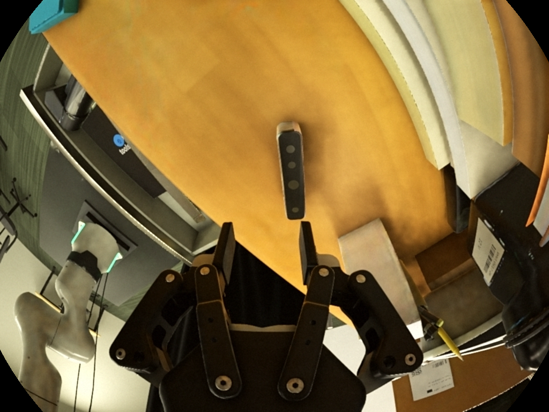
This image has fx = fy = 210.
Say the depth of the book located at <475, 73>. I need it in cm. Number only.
5.4
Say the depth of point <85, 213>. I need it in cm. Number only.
47.4
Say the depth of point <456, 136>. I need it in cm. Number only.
10.4
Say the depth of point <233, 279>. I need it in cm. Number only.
109.3
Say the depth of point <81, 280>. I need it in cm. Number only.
37.2
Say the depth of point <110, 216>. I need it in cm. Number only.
48.8
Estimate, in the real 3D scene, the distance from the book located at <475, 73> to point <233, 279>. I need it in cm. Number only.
118.0
